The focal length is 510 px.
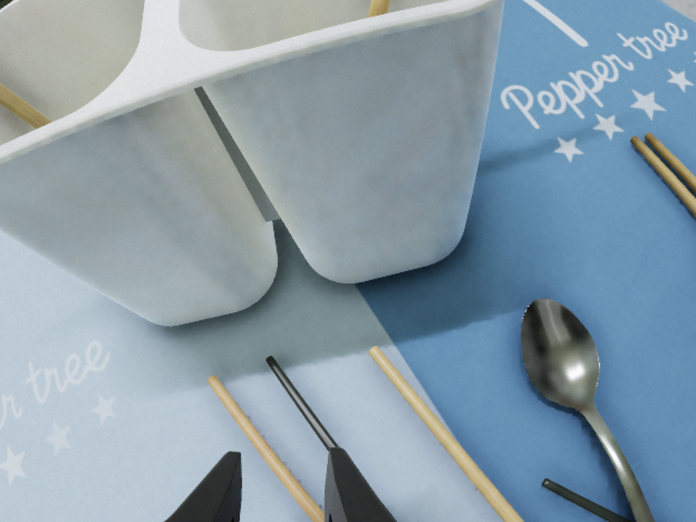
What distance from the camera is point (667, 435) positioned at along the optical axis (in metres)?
0.15

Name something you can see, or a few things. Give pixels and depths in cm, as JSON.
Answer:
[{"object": "black chopstick", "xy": [328, 441], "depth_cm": 16.7}, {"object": "white double utensil holder", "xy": [368, 165], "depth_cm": 12.5}, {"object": "silver spoon", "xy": [566, 360], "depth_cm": 16.9}, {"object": "plain wooden chopstick", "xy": [651, 156], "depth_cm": 19.2}]

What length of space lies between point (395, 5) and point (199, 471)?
180 millimetres

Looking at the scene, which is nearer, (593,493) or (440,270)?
(593,493)

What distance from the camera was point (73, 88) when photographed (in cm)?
15.5

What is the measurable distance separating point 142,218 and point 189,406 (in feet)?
0.30

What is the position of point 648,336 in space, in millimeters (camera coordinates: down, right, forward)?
(28, 114, 168)

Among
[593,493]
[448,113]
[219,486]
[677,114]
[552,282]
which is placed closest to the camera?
[219,486]

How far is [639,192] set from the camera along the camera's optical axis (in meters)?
0.19

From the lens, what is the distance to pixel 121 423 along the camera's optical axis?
0.606 ft

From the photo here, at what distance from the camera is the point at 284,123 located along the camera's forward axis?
0.343ft

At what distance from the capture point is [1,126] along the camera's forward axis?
133 mm

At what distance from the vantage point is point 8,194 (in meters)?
0.10

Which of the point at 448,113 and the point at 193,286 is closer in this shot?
the point at 448,113

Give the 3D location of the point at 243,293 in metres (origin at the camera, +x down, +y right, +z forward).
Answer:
(0.012, -0.038, 0.183)

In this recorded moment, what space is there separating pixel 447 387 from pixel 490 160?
0.10 meters

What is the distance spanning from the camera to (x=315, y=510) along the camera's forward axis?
158 mm

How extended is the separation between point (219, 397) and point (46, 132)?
121 mm
